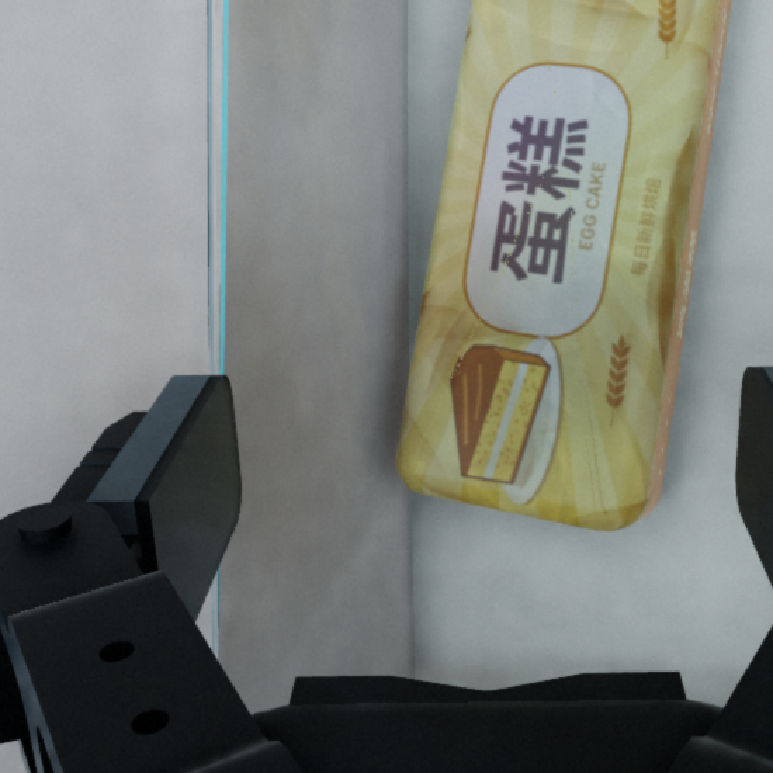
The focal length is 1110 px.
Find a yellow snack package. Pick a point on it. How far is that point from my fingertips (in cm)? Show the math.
Where the fingertips would meet: pixel (487, 432), depth: about 15.4 cm
Yellow snack package: pixel (596, 305), depth: about 25.3 cm
Ahead = object depth - fingertip depth = 25.3 - 15.4 = 9.9 cm
Right of the fingertips: about 2.5 cm
Down from the fingertips: about -1.9 cm
Straight-line distance = sqrt(ahead^2 + right^2 + down^2) = sqrt(9.9^2 + 2.5^2 + (-1.9)^2) = 10.4 cm
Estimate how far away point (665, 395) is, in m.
0.26
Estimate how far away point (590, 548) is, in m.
0.28
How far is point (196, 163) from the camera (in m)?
0.21
